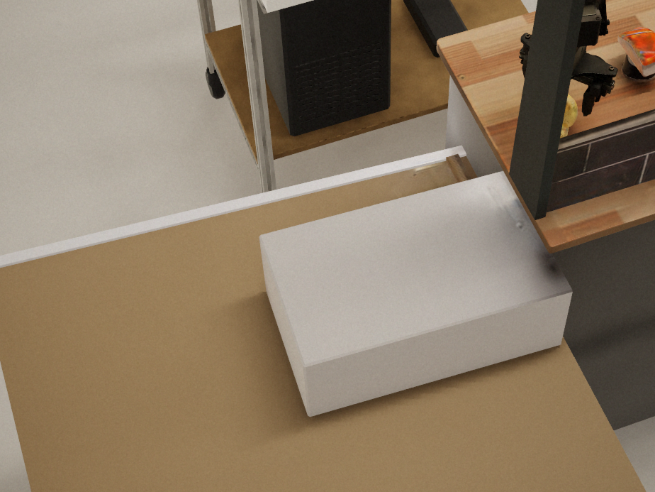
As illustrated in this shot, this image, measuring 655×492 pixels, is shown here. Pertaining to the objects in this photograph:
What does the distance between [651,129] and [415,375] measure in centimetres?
33.3

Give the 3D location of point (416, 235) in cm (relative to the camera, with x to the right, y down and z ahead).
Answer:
(8.9, -1.1, 130.5)

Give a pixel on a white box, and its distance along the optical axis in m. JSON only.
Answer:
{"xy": [480, 285], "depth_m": 1.268}

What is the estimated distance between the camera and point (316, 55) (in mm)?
1814

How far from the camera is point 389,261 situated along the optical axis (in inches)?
50.69

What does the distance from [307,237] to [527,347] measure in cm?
25.2

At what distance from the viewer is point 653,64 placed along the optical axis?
1.353 metres

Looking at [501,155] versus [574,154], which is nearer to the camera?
[574,154]

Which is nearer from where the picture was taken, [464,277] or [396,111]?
[464,277]

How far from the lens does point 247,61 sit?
5.693 ft

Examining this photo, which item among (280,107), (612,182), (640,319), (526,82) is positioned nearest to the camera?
(526,82)

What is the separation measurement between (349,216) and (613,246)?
29.3cm

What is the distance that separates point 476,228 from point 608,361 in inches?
15.72

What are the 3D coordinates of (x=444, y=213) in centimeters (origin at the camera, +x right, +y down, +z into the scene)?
(11.9, -3.3, 131.9)

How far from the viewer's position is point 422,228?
131.0 centimetres

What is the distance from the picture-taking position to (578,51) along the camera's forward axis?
124.4 cm

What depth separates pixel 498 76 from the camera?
4.596 ft

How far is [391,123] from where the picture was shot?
196.1 cm

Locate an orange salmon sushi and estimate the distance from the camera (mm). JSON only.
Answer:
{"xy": [634, 43], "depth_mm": 1353}
